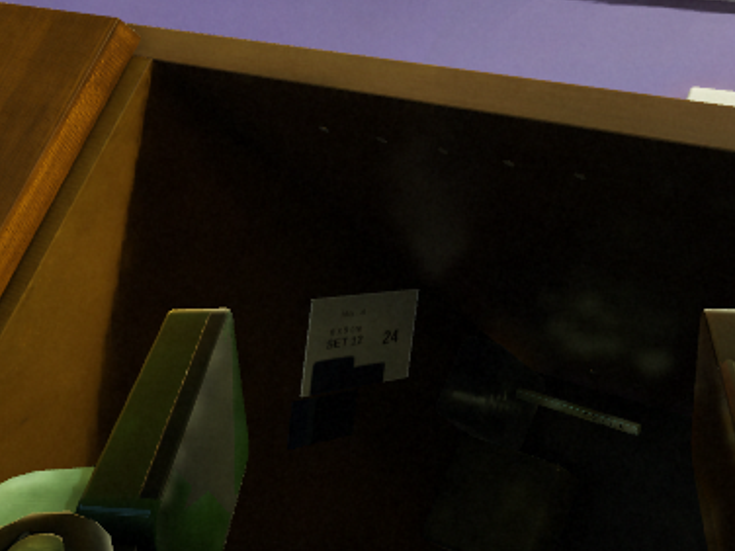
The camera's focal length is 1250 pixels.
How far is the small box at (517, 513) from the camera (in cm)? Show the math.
Physical size ≈ 8.0 cm
Edge pixels: (442, 483), (562, 531)
Size in the image = sqrt((562 - 442)^2 + (531 - 483)^2) = 129 px
Depth = focal length * physical size / size in the image = 1250 * 8.0 / 129 = 77.5 cm
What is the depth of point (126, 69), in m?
0.538
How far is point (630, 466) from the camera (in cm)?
76.4
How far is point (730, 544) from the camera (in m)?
0.123
